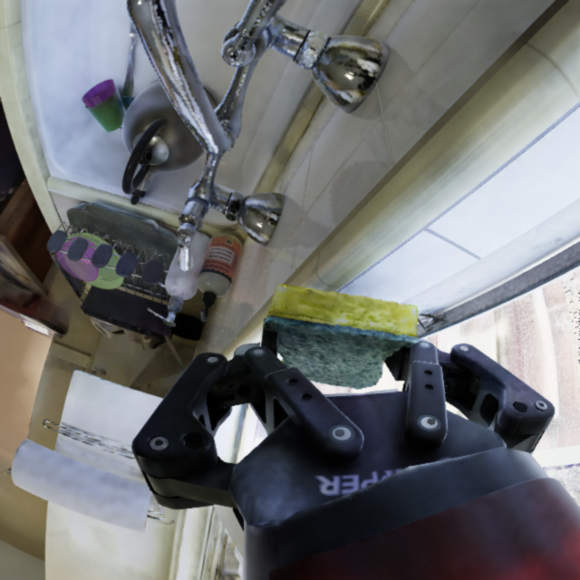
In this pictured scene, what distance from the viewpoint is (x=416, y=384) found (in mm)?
87

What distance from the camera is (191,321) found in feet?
3.56

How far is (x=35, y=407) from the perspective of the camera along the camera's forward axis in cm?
107.4

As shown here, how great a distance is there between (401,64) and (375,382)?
0.21 meters

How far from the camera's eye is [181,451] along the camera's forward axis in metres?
0.07

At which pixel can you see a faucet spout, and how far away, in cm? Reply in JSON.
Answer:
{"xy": [198, 113], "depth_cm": 17.5}

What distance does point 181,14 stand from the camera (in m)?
0.33

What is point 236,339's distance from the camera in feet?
1.21

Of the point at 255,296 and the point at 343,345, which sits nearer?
the point at 343,345

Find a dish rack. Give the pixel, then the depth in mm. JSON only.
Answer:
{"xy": [135, 234], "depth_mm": 608}

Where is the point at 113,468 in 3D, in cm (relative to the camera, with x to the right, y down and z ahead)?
(-39.8, 40.2, 50.1)

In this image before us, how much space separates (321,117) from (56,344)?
1679mm

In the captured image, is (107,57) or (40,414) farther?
(40,414)

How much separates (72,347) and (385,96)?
1741 mm

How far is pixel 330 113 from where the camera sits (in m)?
0.26

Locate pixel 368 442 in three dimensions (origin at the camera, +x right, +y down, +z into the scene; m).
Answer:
(0.022, 0.042, 0.073)

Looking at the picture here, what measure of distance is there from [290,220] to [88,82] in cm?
59.5

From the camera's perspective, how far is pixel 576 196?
0.248 ft

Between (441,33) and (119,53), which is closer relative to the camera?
(441,33)

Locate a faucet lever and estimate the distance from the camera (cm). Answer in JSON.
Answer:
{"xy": [241, 46], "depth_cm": 12.1}

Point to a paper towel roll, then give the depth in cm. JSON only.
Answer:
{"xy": [122, 497], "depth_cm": 38.9}

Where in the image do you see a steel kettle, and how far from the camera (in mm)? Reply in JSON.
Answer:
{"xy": [151, 101], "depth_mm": 400}

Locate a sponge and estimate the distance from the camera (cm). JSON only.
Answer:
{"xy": [330, 349], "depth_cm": 15.0}
